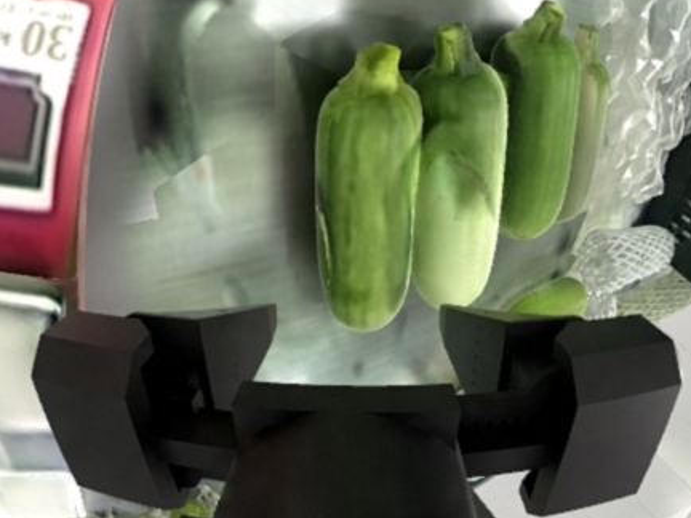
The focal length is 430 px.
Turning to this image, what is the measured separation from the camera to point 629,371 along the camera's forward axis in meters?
0.09

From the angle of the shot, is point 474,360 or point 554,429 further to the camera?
point 474,360

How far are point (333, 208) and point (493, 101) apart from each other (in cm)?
10.9

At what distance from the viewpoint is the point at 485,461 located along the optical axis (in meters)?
0.10

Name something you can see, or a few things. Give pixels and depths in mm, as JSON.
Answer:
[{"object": "clear wrap", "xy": [672, 13], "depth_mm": 322}]

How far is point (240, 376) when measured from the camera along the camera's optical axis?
0.15 m

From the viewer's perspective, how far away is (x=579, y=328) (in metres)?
0.11

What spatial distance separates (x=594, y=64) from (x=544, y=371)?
0.28m

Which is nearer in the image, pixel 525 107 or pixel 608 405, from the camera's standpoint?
pixel 608 405

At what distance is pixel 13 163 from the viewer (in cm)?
11.6

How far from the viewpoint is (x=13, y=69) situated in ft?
0.35

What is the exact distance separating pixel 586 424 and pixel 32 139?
187mm

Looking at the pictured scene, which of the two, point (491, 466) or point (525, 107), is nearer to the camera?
point (491, 466)

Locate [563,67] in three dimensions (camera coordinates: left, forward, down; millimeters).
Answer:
(-138, 228, -117)

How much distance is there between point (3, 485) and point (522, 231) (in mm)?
386

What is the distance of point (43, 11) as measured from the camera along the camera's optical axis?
0.357ft

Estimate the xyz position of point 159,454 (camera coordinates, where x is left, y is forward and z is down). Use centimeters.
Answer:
(5.3, 10.9, 5.8)

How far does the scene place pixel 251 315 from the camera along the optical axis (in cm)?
16.2
